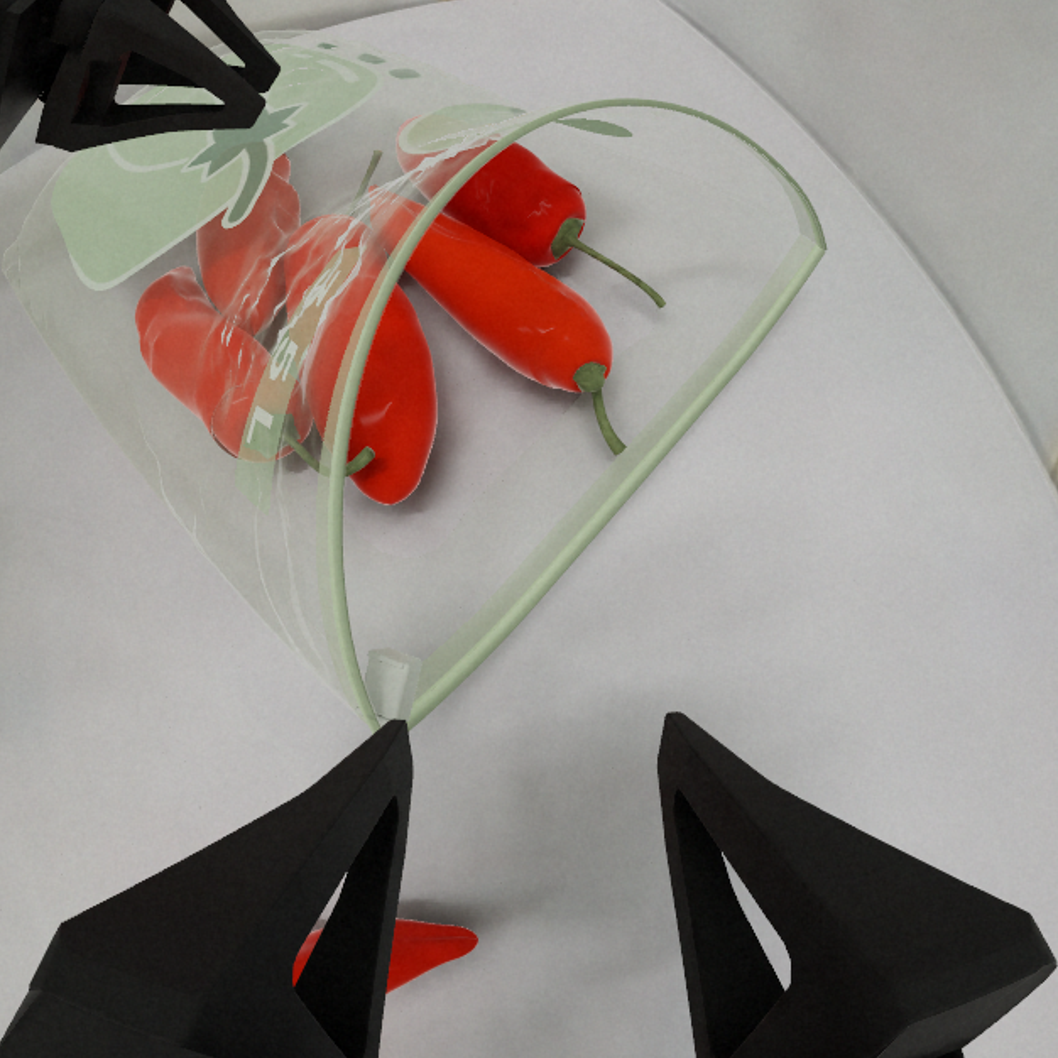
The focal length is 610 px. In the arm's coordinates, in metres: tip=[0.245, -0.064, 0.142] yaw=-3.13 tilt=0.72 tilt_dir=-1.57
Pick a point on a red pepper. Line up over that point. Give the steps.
Red pepper: at (460, 256)
Going straight down, the gripper lands at: (530, 736)
Gap right in the picture ≈ -0.027 m
Gap up in the picture ≈ 0.155 m
Picture right, in the arm's axes = (cos(yaw), sin(yaw)) = (cos(-3.13), sin(-3.13)) = (-1.000, -0.012)
Picture up, in the arm's axes = (-sin(yaw), cos(yaw)) = (0.012, -1.000)
Move = gap right · picture right + gap up · picture up = -0.027 · (-1.000, -0.012) + 0.155 · (0.012, -1.000) = (0.029, -0.155) m
Target = tip + move = (0.245, -0.064) + (0.029, -0.155) = (0.274, -0.219) m
Distance to move = √(0.029² + (-0.155)²) = 0.158 m
Lined up before moving (within 0.02 m)? 0.158 ≥ 0.02, so no
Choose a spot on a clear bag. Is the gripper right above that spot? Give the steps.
Clear bag: at (267, 342)
Going straight down, the gripper lands at: (530, 736)
Gap right in the picture ≈ -0.068 m
Gap up in the picture ≈ 0.091 m
Picture right, in the arm's axes = (cos(yaw), sin(yaw)) = (cos(-3.13), sin(-3.13)) = (-1.000, -0.012)
Picture up, in the arm's axes = (-sin(yaw), cos(yaw)) = (0.012, -1.000)
Move = gap right · picture right + gap up · picture up = -0.068 · (-1.000, -0.012) + 0.091 · (0.012, -1.000) = (0.069, -0.090) m
Target = tip + move = (0.245, -0.064) + (0.069, -0.090) = (0.314, -0.154) m
Distance to move = √(0.069² + (-0.090)²) = 0.113 m
Lined up (within 0.02 m)? 0.113 ≥ 0.02, so no
